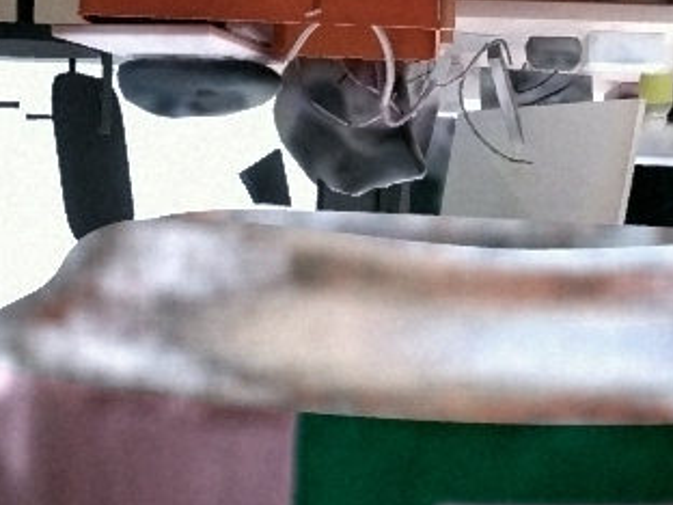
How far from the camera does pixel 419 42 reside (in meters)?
1.667

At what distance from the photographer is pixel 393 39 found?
1668mm

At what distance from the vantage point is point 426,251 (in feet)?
0.172

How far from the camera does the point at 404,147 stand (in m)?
1.835

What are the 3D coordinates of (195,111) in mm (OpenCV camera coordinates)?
(-174, -176, 1580)

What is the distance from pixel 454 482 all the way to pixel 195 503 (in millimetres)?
10

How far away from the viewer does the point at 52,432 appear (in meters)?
0.055

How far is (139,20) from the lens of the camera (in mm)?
1450

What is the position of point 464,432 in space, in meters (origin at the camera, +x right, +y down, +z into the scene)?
(0.005, 0.007, 0.047)

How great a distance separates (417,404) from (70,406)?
0.050 feet

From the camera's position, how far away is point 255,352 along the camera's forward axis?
50 millimetres

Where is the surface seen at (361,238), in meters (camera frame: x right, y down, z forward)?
(0.001, -0.001, 0.053)

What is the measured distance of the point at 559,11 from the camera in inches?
68.48

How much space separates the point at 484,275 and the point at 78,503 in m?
0.019

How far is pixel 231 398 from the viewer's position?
5.0cm
